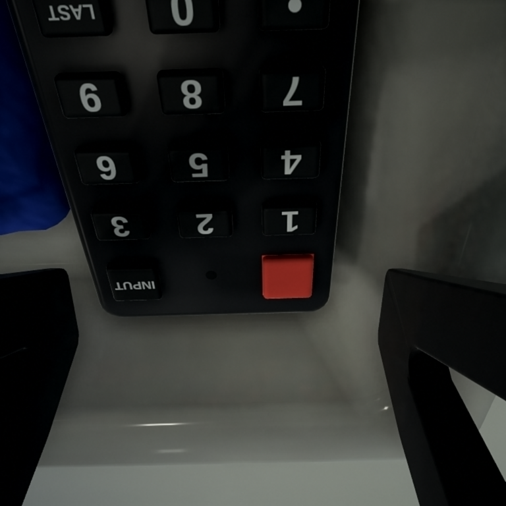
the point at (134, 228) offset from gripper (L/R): Left: 16 millimetres
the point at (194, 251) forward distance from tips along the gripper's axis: 9 millimetres
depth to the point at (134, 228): 77 millimetres
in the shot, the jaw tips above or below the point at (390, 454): Above
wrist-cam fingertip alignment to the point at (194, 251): Left: 7 millimetres / up: 6 millimetres
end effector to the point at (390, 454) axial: 5 millimetres
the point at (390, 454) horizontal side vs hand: Right
